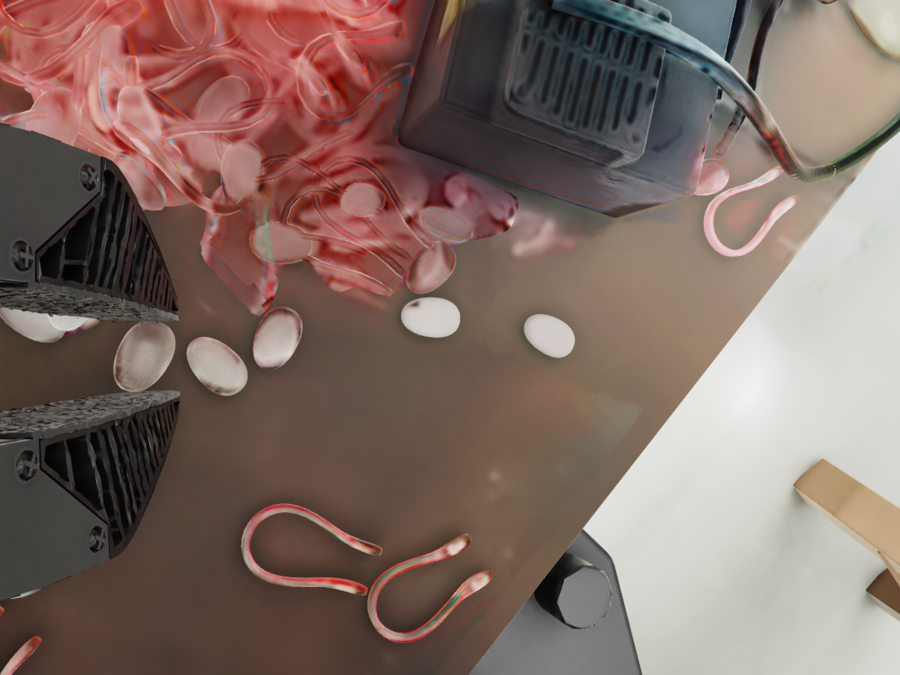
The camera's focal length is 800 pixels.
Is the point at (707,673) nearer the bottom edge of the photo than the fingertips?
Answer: Yes.
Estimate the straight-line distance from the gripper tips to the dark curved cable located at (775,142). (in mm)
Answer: 180 mm.
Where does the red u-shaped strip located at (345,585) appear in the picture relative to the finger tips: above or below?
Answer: Below.
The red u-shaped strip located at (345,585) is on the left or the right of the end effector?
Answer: Right.
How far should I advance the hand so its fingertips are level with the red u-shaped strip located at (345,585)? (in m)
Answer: 0.03 m.
